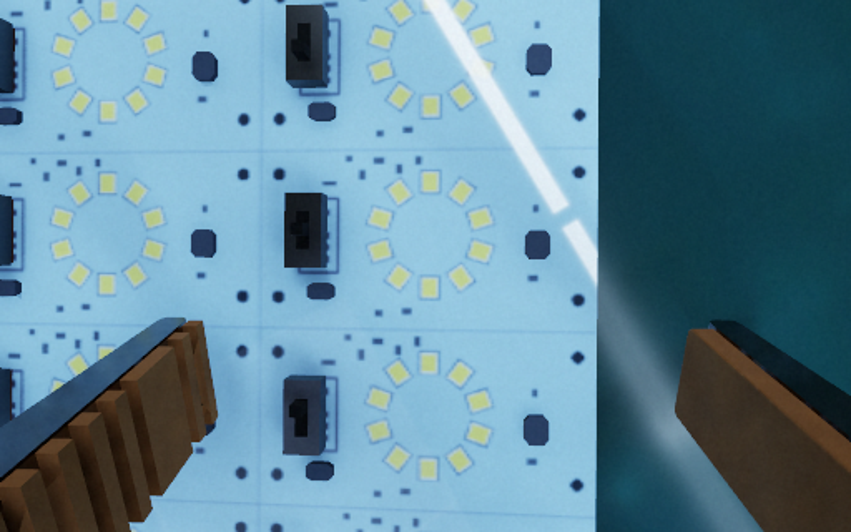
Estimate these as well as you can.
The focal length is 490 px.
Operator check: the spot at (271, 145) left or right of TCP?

left

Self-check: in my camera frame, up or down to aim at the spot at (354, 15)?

up

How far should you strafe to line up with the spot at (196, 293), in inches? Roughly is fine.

2 to the left

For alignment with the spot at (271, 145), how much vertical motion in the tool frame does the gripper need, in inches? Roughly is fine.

1 up

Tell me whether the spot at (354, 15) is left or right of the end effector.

left

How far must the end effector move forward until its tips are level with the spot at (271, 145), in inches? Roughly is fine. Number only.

1

